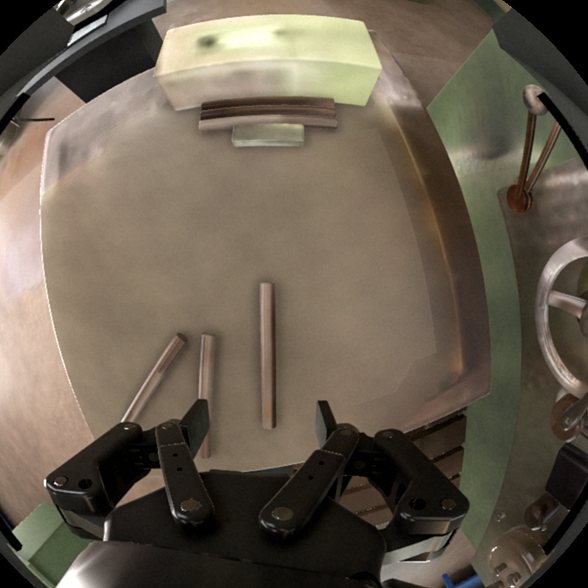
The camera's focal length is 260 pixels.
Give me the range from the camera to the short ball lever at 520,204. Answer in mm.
271
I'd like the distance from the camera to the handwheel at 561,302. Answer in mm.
219
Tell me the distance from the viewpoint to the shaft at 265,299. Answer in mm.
197
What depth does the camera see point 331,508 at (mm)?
59
